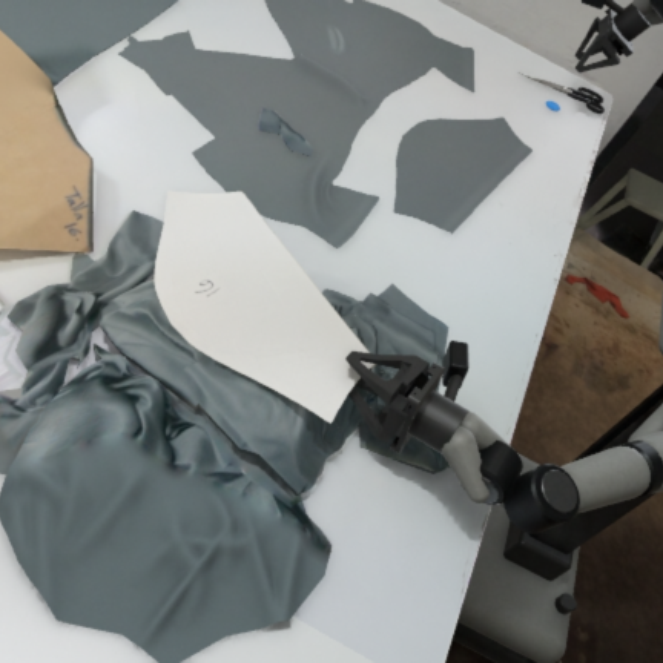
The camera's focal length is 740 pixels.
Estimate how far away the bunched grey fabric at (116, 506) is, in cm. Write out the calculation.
Actual span: about 31.1 cm
Endpoints: (26, 436), (269, 624)
Span in the image = sqrt((269 - 26)^2 + (624 - 436)^2) = 307 px
Depth = focal length * actual span / span in the image = 740 * 31.1 / 307 = 75.0 cm
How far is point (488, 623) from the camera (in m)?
1.592
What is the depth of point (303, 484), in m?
0.822
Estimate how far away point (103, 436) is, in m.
0.750
